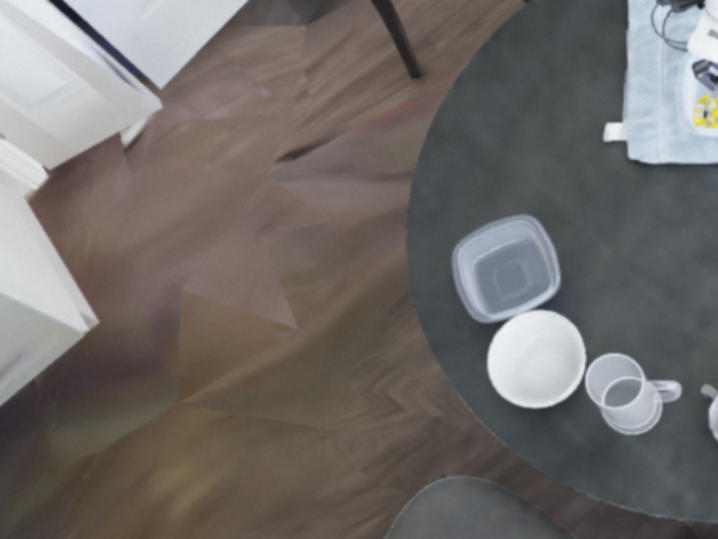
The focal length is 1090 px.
Determine whether the clear glass mug at x=643, y=406 is located at a distance greater than 3 m from the camera. -> no
Quick one: the white bowl at x=525, y=374 or the spot at pixel x=304, y=115, which is farther out from the camera? Answer in a sentence. -> Of the spot at pixel x=304, y=115 and the white bowl at x=525, y=374, the more distant from the viewpoint is the spot at pixel x=304, y=115.
If I'm looking through this camera, how far away is the empty clear plastic container at x=500, y=253 in m? Answer in a sentence. -> Measured from the camera, the empty clear plastic container at x=500, y=253 is 1.94 m away.
please estimate depth for the spot at pixel x=88, y=359
I need it in m. Answer in a sentence. -> The picture puts the spot at pixel x=88, y=359 at a depth of 3.13 m.
